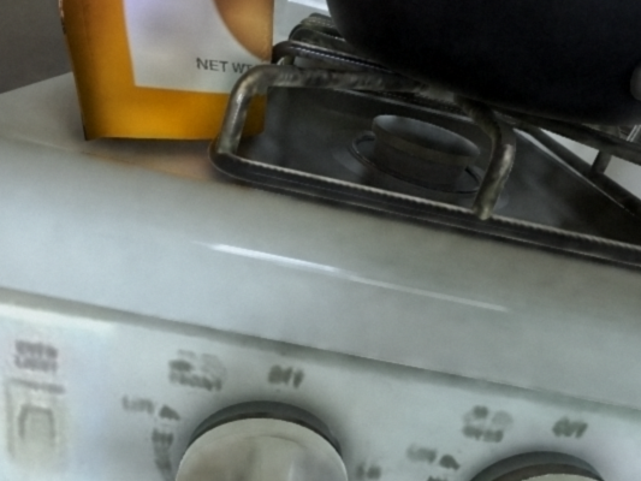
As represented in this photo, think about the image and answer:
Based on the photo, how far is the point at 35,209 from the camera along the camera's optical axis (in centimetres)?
10.1

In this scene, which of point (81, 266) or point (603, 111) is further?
point (603, 111)

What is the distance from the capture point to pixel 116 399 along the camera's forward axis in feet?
0.401

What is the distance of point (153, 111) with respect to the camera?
152 millimetres

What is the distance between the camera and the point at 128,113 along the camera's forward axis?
0.147 m

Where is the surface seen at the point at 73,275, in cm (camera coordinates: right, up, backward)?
(-6.5, -0.9, -10.7)

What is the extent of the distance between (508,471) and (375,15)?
0.171 metres

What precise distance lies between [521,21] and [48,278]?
0.537 feet

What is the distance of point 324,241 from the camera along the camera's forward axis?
0.108 metres

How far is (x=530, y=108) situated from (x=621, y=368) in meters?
0.103

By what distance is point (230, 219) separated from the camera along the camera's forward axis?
0.106 meters

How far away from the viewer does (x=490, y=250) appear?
4.63 inches

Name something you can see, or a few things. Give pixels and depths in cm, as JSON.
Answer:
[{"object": "burner knob", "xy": [239, 456], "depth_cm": 11.1}, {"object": "frying pan", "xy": [591, 63], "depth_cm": 14.2}, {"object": "burner cap", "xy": [437, 138], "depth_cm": 23.2}]

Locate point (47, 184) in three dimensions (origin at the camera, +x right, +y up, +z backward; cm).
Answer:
(-6.9, 1.4, -10.1)

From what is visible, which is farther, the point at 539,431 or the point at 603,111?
the point at 603,111

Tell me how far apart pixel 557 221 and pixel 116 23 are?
22.3 cm

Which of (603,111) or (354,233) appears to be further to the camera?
(603,111)

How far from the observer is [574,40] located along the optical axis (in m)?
0.137
